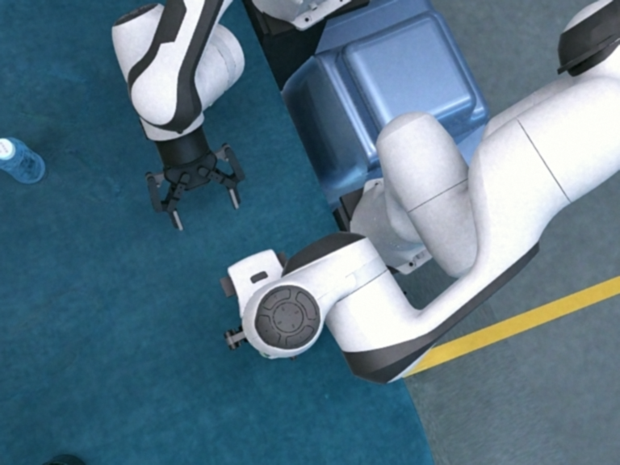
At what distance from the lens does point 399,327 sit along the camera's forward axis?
87.7 cm

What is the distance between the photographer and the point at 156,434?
137.6 centimetres

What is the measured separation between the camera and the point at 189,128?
1127 millimetres

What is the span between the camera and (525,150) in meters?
0.802

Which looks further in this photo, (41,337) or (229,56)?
(41,337)

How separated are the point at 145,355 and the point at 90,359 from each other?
0.314 feet

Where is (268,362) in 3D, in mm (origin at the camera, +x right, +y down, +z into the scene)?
(-75, 234, 1418)

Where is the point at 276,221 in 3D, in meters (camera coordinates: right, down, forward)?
(-0.062, -0.020, 1.455)

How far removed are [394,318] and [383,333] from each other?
0.069 feet

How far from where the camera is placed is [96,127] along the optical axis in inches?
56.50

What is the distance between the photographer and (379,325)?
2.871ft

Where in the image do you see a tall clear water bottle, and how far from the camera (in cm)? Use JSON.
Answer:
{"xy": [26, 166], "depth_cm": 130.6}

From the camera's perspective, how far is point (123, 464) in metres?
1.362

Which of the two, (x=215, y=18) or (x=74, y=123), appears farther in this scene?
(x=74, y=123)

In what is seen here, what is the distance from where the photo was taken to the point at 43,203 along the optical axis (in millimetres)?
1405

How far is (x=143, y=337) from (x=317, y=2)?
69.5 cm

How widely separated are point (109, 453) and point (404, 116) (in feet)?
2.519

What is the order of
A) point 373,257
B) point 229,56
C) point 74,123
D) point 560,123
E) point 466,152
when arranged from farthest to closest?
point 466,152, point 74,123, point 229,56, point 373,257, point 560,123
